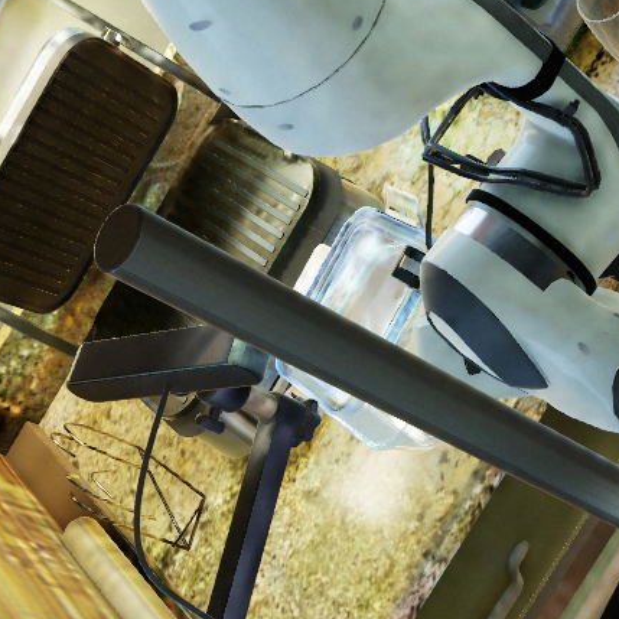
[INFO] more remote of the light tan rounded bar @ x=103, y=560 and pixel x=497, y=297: the light tan rounded bar @ x=103, y=560
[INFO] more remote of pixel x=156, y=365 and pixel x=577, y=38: pixel x=577, y=38
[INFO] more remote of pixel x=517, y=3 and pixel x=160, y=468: pixel x=160, y=468
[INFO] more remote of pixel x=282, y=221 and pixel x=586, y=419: pixel x=282, y=221
